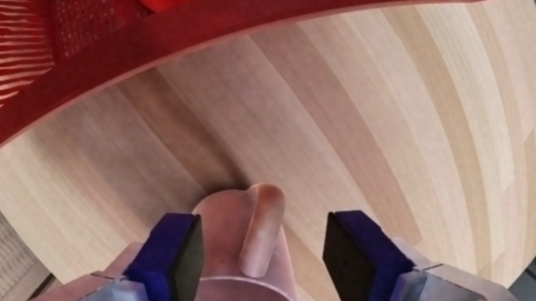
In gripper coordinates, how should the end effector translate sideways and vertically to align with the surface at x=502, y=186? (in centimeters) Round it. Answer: Right by 33 centimeters, then down by 4 centimeters
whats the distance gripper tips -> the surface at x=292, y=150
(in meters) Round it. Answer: 0.12 meters
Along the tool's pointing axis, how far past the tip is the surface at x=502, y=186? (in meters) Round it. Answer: 0.12 meters
